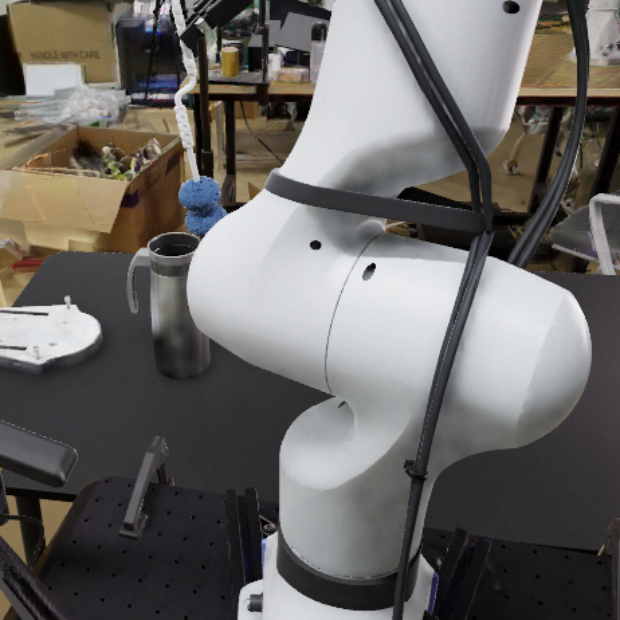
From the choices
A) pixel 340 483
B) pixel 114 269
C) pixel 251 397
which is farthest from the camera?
pixel 114 269

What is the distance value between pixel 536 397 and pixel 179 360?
2.656 feet

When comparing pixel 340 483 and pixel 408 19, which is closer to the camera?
pixel 408 19

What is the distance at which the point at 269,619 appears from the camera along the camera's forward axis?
556mm

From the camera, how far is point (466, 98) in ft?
1.246

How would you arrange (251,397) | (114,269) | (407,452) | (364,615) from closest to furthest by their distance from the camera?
1. (407,452)
2. (364,615)
3. (251,397)
4. (114,269)

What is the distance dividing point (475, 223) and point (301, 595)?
316mm

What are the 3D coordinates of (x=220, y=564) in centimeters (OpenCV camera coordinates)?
(-9.7, 27.2, 74.4)

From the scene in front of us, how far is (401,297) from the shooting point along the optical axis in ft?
1.329

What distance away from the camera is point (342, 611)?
0.536 m

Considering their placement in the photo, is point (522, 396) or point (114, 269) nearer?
point (522, 396)

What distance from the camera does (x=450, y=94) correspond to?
1.211 feet

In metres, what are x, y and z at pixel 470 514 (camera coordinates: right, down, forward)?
(0.200, 0.265, 0.958)

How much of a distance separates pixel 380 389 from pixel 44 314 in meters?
0.999

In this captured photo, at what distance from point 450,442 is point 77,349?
0.887m

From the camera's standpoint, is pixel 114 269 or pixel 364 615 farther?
pixel 114 269

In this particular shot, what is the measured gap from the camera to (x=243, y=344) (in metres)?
0.456

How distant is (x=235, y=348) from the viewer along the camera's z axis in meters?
0.466

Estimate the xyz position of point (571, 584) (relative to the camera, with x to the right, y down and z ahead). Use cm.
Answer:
(25.4, 27.5, 75.8)

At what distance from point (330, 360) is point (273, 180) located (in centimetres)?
11.5

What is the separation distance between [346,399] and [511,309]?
111 millimetres

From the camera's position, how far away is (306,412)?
541mm

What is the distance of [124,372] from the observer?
115.9 centimetres
